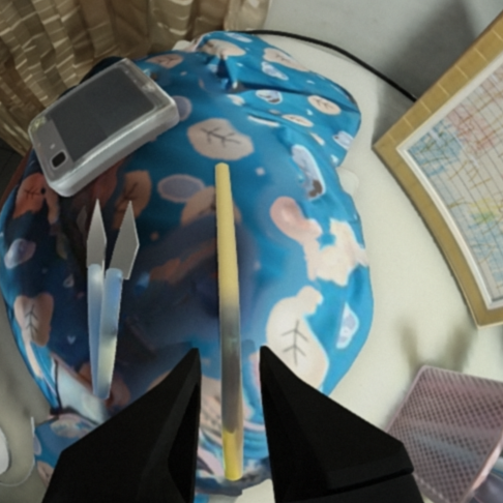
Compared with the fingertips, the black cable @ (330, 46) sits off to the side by 110 mm right.
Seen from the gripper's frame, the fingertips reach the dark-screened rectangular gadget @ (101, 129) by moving 72 mm left, 101 mm up and 65 mm forward.
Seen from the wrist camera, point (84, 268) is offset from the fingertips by 81 mm left.
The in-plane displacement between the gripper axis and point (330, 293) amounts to 52 mm right and 16 mm up.
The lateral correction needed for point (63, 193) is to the left.
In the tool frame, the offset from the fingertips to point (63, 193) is 94 mm left, 67 mm up and 54 mm forward.
